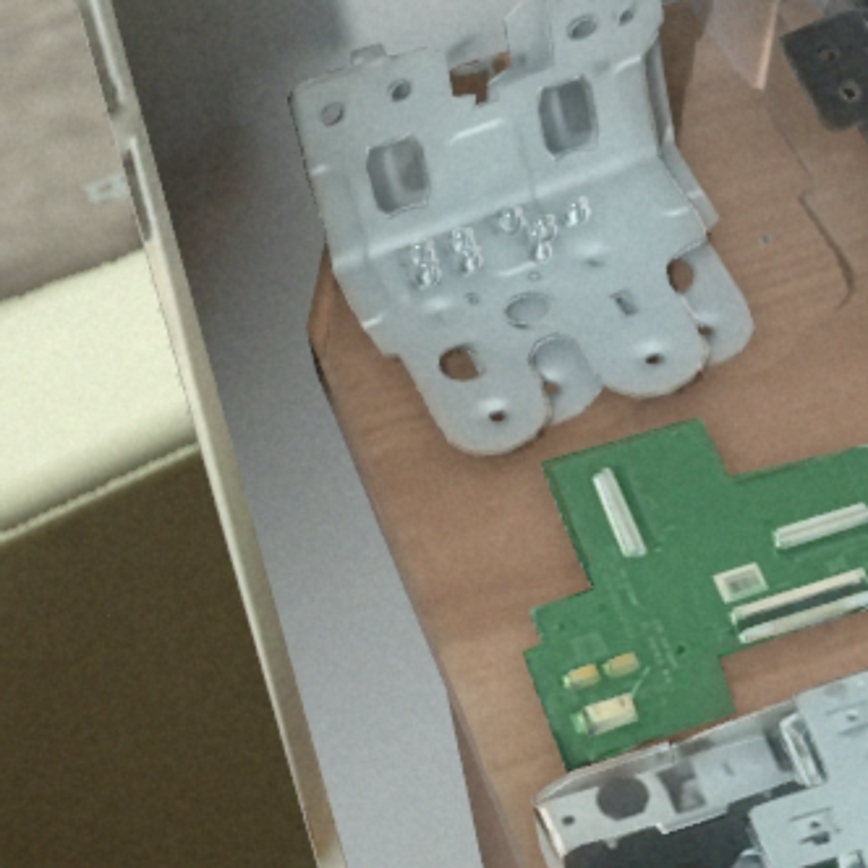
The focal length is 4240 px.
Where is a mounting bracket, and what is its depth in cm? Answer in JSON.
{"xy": [487, 163], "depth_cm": 121.1}
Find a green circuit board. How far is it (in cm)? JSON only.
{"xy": [634, 539], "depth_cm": 114.1}
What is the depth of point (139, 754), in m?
1.150
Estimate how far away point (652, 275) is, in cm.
120.0
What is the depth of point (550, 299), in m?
1.197
